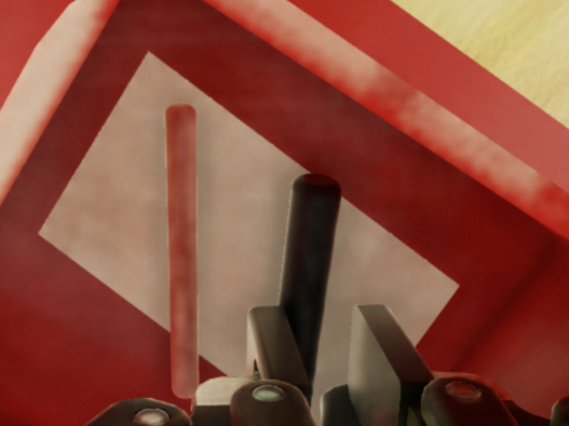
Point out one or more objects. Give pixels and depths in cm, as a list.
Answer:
- thin reddish-pink rod (179, 311): 16.1 cm
- dark pen (308, 308): 16.1 cm

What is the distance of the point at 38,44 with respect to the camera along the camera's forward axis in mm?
55

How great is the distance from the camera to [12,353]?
166 millimetres

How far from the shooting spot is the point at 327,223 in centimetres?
15.5

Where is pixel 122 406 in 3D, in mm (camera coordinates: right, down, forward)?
(-24, 29, 117)

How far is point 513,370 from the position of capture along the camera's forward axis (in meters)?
0.17

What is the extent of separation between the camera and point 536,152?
0.07 meters

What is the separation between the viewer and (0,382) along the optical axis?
169mm

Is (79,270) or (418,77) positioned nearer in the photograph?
(418,77)

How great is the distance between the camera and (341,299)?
0.574ft

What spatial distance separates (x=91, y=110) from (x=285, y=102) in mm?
38

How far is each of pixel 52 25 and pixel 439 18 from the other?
117 millimetres

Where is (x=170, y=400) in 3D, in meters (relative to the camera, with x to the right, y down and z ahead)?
(-0.026, 0.043, 0.179)

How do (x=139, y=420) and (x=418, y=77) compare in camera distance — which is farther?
(x=139, y=420)

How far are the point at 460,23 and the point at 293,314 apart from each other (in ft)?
0.22

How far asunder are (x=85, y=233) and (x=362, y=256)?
59 millimetres

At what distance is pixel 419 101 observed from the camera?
70 millimetres

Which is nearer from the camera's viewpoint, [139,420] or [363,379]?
[139,420]
